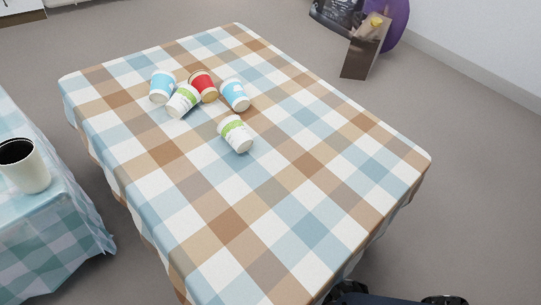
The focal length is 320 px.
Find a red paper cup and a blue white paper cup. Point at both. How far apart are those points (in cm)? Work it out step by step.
Red paper cup: pixel (204, 81), depth: about 91.6 cm
Blue white paper cup: pixel (229, 92), depth: about 91.0 cm
Gap across the image: about 7.8 cm
Depth gap = 91.6 - 91.0 = 0.6 cm
Total distance = sqrt(gap across the image^2 + depth gap^2) = sqrt(7.8^2 + 0.6^2) = 7.8 cm
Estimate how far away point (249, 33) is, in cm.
124.8
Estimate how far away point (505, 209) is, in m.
1.380
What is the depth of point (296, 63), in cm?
114.9
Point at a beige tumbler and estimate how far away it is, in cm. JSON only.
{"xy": [20, 167], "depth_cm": 67.8}
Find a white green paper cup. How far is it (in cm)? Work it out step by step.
Pixel: (233, 134)
Edges: (224, 119), (250, 146)
Apparent size = sqrt((250 - 224)^2 + (146 - 119)^2) = 37 px
Actual size: about 10.0 cm
Distance from the camera = focal length * actual size / apparent size = 320 * 10.0 / 37 = 86.5 cm
